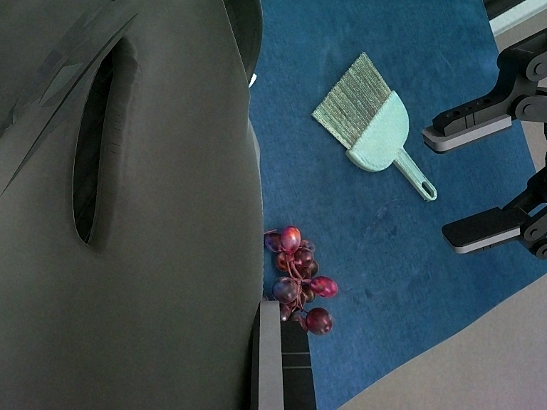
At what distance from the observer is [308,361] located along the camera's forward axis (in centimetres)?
9.5

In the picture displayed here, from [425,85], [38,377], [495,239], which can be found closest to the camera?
[38,377]

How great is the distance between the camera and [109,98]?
0.260 feet

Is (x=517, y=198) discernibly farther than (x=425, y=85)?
No

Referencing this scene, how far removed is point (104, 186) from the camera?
2.98 inches

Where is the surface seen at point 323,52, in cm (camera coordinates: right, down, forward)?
(5.6, -17.1, 45.2)

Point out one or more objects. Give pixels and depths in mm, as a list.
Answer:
- light green hand broom (381, 112): 471 mm

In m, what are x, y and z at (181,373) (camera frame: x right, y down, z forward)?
(-0.017, 0.031, 0.075)

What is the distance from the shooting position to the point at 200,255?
0.292ft

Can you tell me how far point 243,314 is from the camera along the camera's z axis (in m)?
0.096

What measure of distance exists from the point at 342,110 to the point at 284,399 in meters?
0.391

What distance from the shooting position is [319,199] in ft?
1.363

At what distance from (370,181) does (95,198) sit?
37.8 cm

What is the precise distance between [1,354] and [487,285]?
0.579 m

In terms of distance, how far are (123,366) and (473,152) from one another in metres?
0.592

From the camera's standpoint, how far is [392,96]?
0.486 m

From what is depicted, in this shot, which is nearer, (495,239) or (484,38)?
(495,239)

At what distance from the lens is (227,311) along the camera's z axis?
0.092 m
